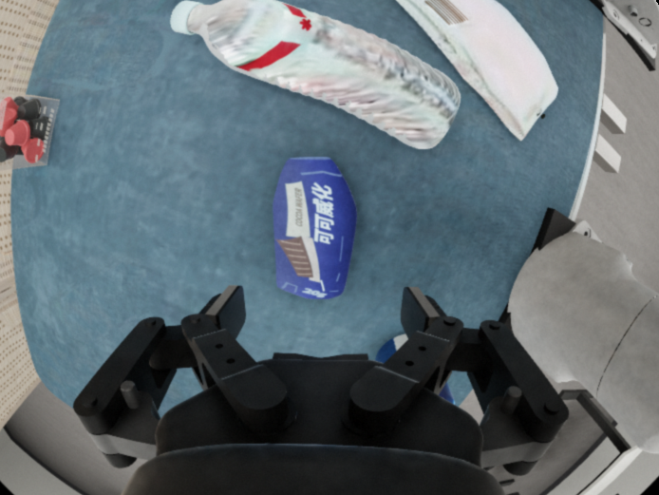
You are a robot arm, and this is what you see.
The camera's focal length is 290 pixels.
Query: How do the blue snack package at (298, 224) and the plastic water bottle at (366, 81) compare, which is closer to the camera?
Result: the plastic water bottle
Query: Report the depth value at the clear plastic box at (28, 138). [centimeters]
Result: 17.1 cm
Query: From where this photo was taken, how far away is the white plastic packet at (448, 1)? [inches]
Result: 6.8 in
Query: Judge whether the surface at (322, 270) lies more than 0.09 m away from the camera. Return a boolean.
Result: true
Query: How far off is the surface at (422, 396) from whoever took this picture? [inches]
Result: 2.6 in
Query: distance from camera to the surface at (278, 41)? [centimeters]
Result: 14.9 cm
